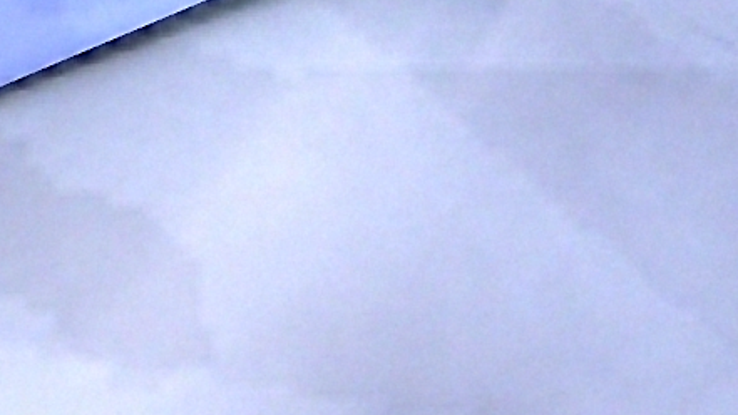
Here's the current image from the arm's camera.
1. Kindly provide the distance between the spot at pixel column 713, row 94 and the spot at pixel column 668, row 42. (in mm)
About 20 millimeters, straight-line.
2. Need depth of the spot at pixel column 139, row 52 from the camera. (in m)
I'd estimate 0.355 meters.
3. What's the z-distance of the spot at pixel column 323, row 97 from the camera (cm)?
Close to 34.6 centimeters.
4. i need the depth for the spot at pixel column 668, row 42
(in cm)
36.3 centimeters from the camera.
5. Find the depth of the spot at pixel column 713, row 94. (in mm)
Roughly 350 millimeters from the viewpoint.
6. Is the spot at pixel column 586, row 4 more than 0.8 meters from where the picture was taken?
No
